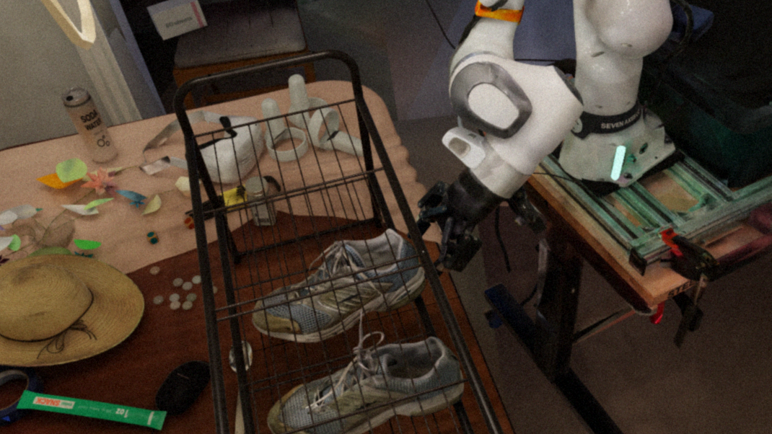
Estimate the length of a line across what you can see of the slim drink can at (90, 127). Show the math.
Actual span ≈ 17.4 cm
Edges: (71, 88), (108, 161)
Span in pixels = sqrt((108 - 71)^2 + (161 - 88)^2) = 82 px
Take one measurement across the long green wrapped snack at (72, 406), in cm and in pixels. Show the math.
Actual span ≈ 23.5 cm
Edges: (20, 399), (163, 420)
Span in pixels = sqrt((163 - 20)^2 + (420 - 399)^2) = 145 px
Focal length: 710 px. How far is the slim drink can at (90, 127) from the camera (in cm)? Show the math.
Distance from the camera = focal length * actual span / span in pixels = 710 * 17.4 / 82 = 150.7 cm
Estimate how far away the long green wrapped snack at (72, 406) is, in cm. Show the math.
Distance from the camera = focal length * actual span / span in pixels = 710 * 23.5 / 145 = 115.1 cm
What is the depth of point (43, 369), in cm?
124.0
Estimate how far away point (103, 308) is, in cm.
126.7
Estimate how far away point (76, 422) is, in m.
1.164
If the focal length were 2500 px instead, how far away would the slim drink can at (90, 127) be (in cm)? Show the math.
Distance from the camera = focal length * actual span / span in pixels = 2500 * 17.4 / 82 = 530.5 cm
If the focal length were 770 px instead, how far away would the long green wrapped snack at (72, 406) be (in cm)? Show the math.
Distance from the camera = focal length * actual span / span in pixels = 770 * 23.5 / 145 = 124.8 cm
